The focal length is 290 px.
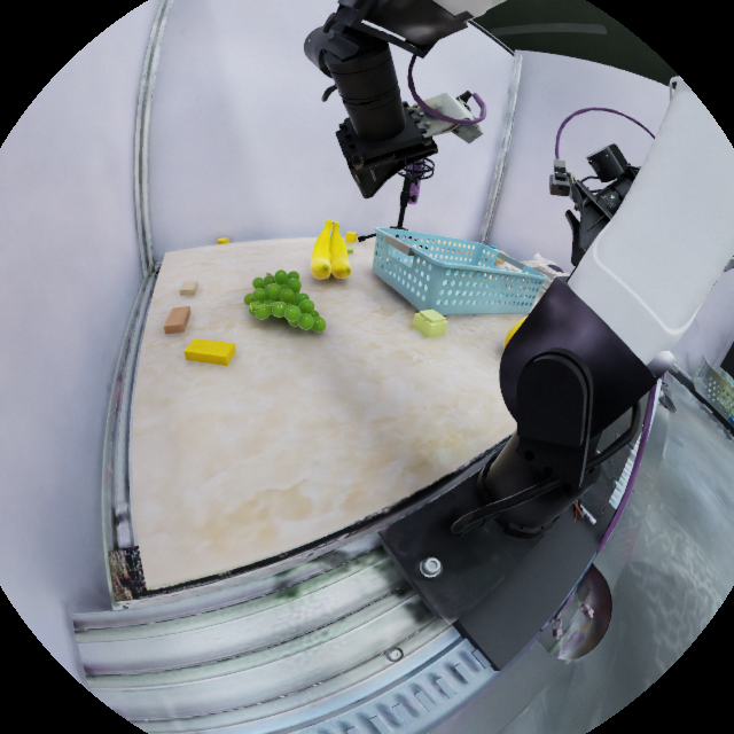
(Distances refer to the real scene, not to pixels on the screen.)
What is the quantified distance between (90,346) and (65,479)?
0.582 feet

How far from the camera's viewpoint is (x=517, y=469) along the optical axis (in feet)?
0.475

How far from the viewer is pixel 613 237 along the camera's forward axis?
78 mm

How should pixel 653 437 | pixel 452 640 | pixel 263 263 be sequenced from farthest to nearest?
pixel 263 263 > pixel 653 437 > pixel 452 640

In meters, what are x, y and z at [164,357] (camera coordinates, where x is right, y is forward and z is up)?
(-0.218, 0.265, 0.010)

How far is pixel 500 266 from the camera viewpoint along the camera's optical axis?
843 millimetres

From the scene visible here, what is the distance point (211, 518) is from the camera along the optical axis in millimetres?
151

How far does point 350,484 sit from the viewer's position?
192 mm

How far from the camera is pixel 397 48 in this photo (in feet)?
1.610

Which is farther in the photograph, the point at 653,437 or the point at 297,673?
the point at 653,437

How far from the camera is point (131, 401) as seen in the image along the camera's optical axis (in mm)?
268

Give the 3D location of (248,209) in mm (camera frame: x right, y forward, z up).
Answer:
(-304, 638, 404)

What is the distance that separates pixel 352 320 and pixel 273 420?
0.194 metres

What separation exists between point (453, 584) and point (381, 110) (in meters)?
0.367

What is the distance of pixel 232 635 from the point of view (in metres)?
0.099

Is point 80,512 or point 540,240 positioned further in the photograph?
point 540,240

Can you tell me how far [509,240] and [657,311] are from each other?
1163mm
